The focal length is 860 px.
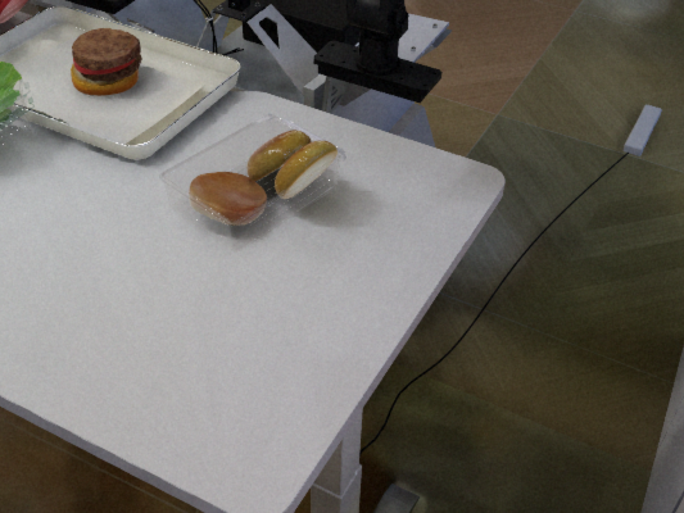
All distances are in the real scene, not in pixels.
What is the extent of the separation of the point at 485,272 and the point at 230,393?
4.667ft

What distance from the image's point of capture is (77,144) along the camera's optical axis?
1.171m

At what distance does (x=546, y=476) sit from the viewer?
176.4 cm

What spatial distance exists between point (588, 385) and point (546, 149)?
91.0 cm

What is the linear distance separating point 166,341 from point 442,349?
1.178 metres

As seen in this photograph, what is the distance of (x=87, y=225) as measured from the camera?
105.1 centimetres

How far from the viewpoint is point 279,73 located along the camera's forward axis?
1728mm

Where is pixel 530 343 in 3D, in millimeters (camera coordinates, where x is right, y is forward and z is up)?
(446, 2032, -205)

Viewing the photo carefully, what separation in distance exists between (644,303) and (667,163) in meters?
0.628

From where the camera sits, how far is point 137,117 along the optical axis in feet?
3.907

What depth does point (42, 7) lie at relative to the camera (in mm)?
3179

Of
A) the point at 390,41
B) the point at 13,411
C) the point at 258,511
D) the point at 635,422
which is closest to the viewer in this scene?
the point at 258,511

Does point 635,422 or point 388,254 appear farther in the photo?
point 635,422

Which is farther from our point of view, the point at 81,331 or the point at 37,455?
the point at 37,455

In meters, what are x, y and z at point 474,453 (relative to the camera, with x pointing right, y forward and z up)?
(0.277, 1.802, -0.413)

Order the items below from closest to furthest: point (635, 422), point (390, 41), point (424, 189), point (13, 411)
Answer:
point (13, 411)
point (424, 189)
point (390, 41)
point (635, 422)

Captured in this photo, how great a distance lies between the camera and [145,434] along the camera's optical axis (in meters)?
0.831

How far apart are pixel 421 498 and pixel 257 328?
921mm

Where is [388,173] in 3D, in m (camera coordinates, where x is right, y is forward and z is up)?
(0.061, 1.141, 0.110)

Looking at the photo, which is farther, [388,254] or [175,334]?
[388,254]

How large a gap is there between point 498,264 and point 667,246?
47.5cm

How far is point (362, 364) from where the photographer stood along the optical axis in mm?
900

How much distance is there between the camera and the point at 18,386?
870 millimetres
